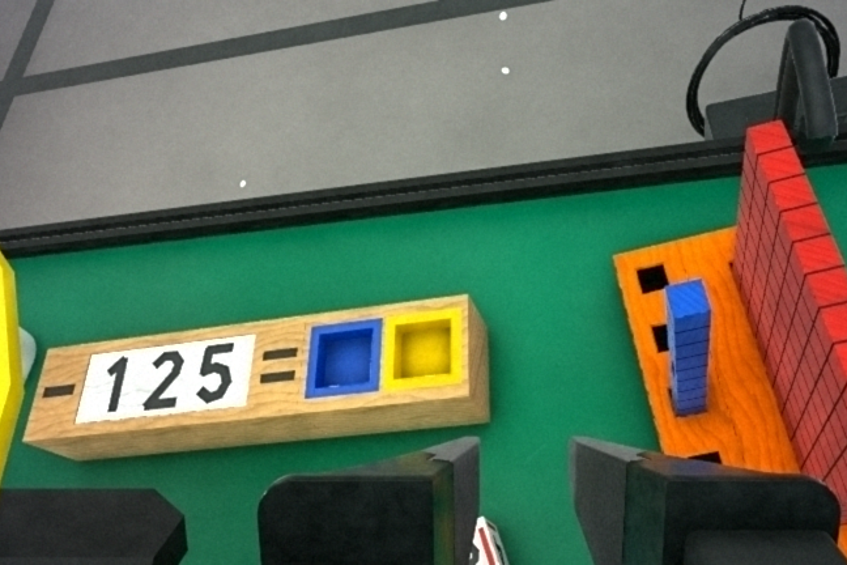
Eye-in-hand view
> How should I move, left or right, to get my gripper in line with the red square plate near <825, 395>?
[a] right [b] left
[a]
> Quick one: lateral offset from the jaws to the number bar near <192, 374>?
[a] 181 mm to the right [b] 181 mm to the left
[b]
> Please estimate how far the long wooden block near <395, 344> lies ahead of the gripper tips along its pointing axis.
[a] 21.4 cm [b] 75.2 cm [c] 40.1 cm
[a]
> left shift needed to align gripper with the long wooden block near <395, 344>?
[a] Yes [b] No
[a]
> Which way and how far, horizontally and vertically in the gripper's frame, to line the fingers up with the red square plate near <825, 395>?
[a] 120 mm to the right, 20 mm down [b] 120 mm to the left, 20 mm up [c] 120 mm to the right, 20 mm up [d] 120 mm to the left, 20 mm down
[a]
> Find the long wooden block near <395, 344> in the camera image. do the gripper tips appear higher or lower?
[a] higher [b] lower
[b]
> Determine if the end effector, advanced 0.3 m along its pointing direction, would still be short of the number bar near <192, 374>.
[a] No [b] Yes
[a]
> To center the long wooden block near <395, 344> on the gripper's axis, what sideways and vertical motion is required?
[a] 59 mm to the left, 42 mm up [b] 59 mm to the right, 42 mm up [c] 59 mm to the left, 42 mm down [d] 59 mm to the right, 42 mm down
[c]
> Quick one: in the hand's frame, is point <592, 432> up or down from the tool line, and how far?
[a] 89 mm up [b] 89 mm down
[b]
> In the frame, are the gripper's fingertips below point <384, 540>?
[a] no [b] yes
[a]
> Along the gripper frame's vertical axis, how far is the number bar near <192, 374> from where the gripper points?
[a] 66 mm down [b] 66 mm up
[a]
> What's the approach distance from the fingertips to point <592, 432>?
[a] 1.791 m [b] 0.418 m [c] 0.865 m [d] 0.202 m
[d]
